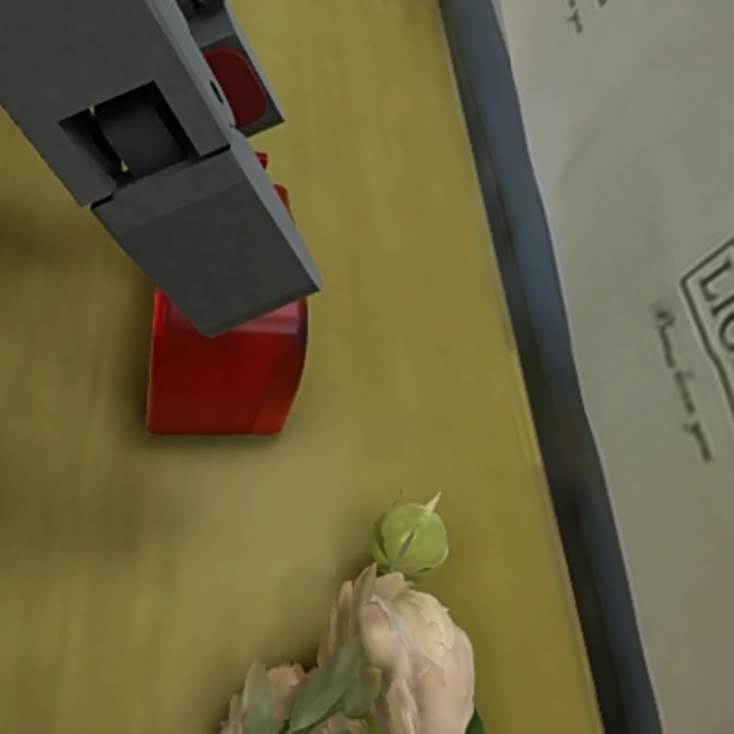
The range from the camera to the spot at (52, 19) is 0.124 meters.
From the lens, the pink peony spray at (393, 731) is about 0.200 meters away.
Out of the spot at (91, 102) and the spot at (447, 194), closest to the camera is the spot at (91, 102).
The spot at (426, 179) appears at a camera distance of 0.419 meters.
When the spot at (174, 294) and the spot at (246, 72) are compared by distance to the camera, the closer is the spot at (174, 294).
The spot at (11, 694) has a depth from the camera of 0.241 meters.
